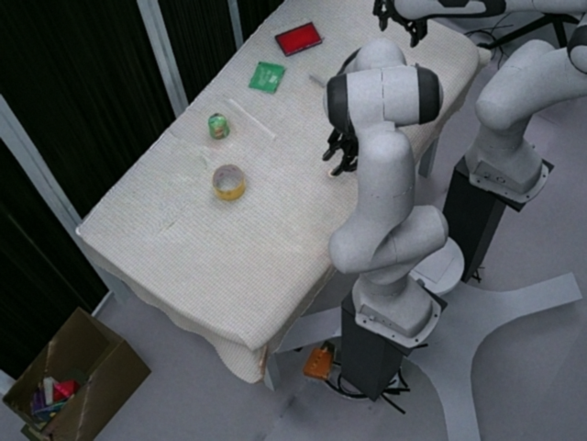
**Let me know the depth of the green packet @ column 271, row 74.
[a] 7.40 m
[b] 2.19 m
[c] 4.93 m
[d] 3.29 m**
b

**What's the front-to-back distance from the surface at column 505, row 70 to the yellow tape roll @ column 223, row 168, relative to the camera?
[a] 0.33 m
[b] 0.19 m
[c] 0.12 m
[d] 0.55 m**
a

**The surface at column 494, row 82 is how far from the camera?
[a] 1.68 m
[b] 3.23 m**
a

**What's the camera's distance to the surface at column 517, row 59?
[a] 3.32 m
[b] 1.70 m**
b

**How distant is the surface at column 489, row 116 from the green packet @ column 271, row 74?
[a] 0.48 m
[b] 0.76 m
[c] 0.31 m**
b

**Find the real distance, not the image one, between the surface at column 404, row 317 and the yellow tape roll @ column 223, row 168.
[a] 2.64 m
[b] 1.30 m
[c] 0.64 m
[d] 0.32 m**
c

**how far away is the surface at column 344, row 231 from the surface at column 494, row 82
[a] 0.16 m
[b] 0.09 m
[c] 0.51 m
[d] 0.28 m**
c

